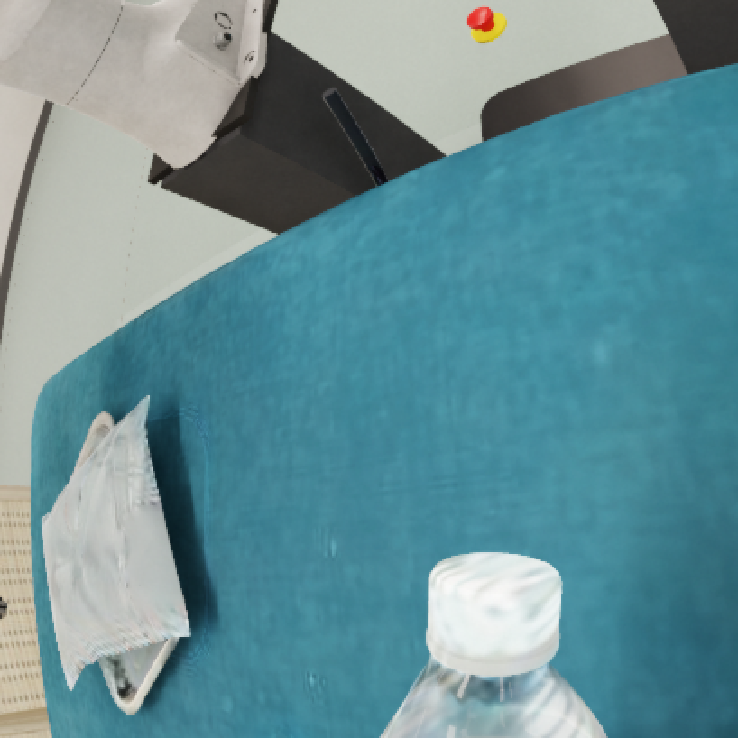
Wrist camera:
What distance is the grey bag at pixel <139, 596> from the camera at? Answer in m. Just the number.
0.434
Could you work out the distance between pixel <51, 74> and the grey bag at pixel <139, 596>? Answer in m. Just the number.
0.436
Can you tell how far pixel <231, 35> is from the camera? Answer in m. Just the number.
0.552
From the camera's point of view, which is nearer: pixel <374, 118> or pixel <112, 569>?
pixel <112, 569>
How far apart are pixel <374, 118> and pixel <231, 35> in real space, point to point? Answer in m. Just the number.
0.207
